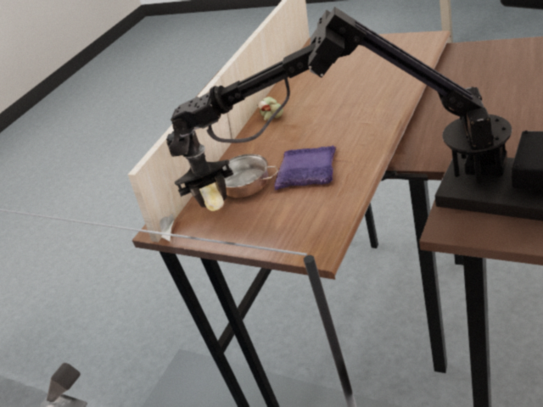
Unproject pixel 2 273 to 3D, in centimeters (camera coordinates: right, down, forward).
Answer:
(-108.3, 28.1, 235.6)

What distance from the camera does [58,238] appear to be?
2.446 metres

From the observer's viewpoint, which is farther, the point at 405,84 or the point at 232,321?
the point at 405,84

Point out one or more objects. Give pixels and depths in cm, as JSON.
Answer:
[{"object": "metal pot", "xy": [250, 168], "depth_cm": 115.9}, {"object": "purple towel", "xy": [320, 160], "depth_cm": 110.2}]

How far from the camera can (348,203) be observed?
1.005 metres

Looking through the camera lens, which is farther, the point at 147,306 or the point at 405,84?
the point at 147,306

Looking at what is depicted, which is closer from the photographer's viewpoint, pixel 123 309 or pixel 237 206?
pixel 237 206

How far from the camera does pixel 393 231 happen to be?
6.505 feet

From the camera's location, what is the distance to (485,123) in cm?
85.8

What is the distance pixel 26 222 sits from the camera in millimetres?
2607

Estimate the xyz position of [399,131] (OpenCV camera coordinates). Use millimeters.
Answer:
(246, -138, 1134)

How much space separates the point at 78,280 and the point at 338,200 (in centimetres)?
148.2

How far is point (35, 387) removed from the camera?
1.844 metres

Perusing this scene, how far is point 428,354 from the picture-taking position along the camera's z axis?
1.584m

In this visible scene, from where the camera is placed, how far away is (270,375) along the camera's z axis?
5.444 ft

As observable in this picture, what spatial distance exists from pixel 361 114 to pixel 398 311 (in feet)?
2.411

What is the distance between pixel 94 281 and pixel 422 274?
1.317m

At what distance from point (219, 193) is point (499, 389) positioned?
0.913 metres
